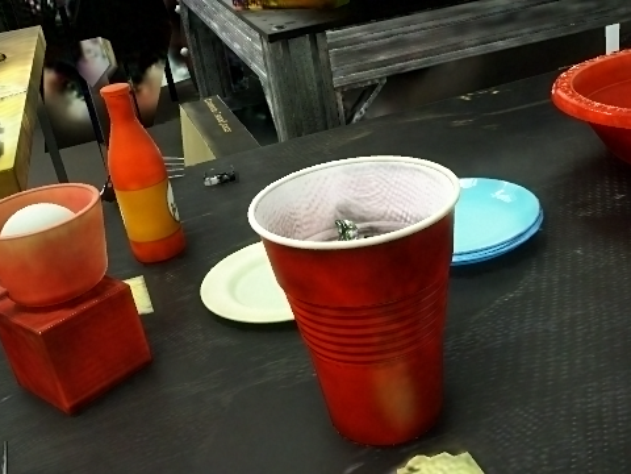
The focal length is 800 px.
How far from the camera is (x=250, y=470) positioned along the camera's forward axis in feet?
1.043

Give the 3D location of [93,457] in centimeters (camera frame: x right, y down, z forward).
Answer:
(-9.3, 9.3, 34.2)

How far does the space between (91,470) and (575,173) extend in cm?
35.2

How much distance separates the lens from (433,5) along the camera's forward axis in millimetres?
717

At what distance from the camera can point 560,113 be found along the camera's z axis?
628 mm

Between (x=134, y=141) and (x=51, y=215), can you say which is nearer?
(x=51, y=215)

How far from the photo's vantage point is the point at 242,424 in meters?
0.345

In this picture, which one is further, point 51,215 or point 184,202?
point 184,202

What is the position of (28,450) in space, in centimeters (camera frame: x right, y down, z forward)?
(-12.5, 9.3, 35.4)

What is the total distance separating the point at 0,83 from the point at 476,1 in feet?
1.834

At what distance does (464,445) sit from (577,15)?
22.51 inches

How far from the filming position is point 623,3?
768mm

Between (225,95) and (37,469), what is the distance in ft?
3.683

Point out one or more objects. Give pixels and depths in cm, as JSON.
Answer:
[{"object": "red cup", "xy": [404, 253], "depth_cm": 26.7}, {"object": "orange teacup", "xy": [40, 256], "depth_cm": 34.9}, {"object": "red block", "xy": [108, 328], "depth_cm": 37.6}, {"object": "red-orange bottle", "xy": [149, 184], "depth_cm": 47.8}]

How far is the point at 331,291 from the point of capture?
274 mm

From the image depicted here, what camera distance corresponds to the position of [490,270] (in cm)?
42.6

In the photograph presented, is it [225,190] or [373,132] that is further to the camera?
[373,132]

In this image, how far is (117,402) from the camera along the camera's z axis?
14.77 inches
